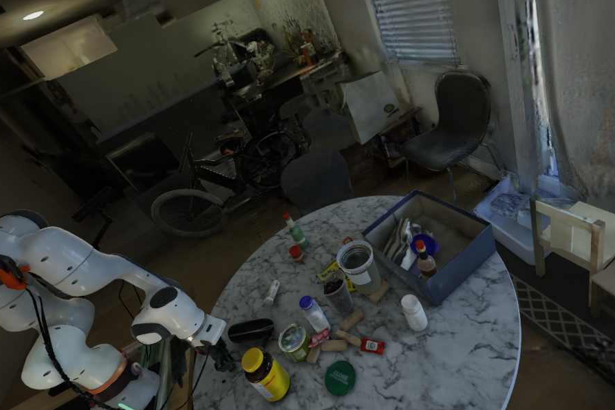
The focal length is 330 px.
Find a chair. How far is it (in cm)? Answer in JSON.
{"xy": [437, 153], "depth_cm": 204.5}
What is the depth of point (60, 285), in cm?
75.0
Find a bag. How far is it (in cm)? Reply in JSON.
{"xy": [355, 93], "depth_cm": 237.8}
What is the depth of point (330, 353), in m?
0.94
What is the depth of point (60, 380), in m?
0.82
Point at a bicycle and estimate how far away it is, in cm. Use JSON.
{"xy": [185, 154], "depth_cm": 259.5}
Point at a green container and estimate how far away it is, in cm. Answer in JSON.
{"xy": [298, 355], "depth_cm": 93.7}
